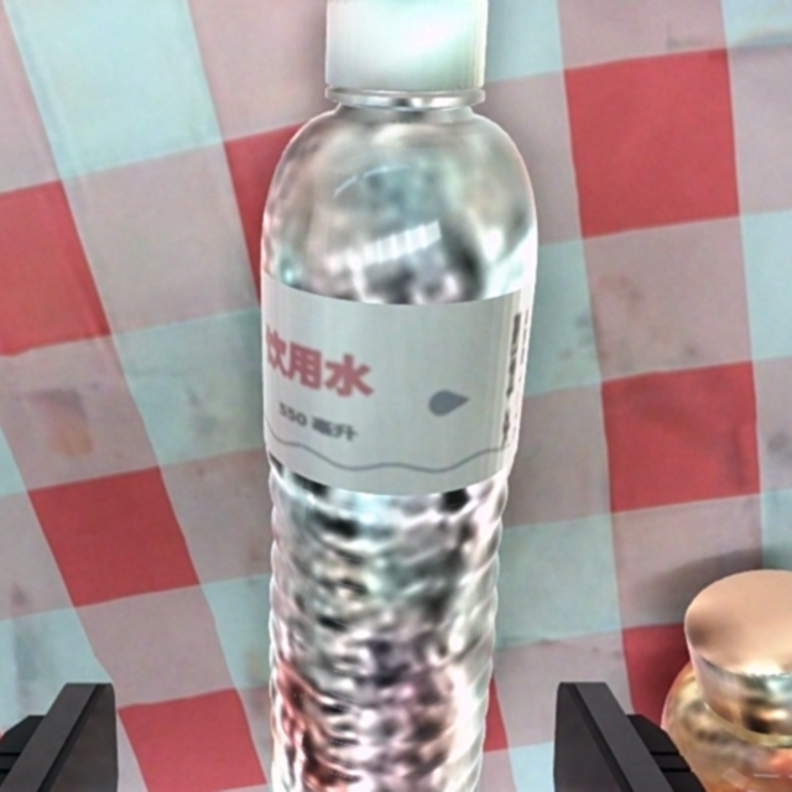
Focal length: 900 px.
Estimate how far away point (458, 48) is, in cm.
16.0
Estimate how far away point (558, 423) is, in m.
0.235
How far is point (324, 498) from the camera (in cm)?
18.5
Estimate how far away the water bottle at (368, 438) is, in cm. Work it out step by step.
True size ~ 5.4 cm
Edges: (264, 438), (518, 438)
Size in the image = 518 - 264 = 254 px
Distance = focal length * true size / size in the image = 900 * 5.4 / 254 = 19.1 cm
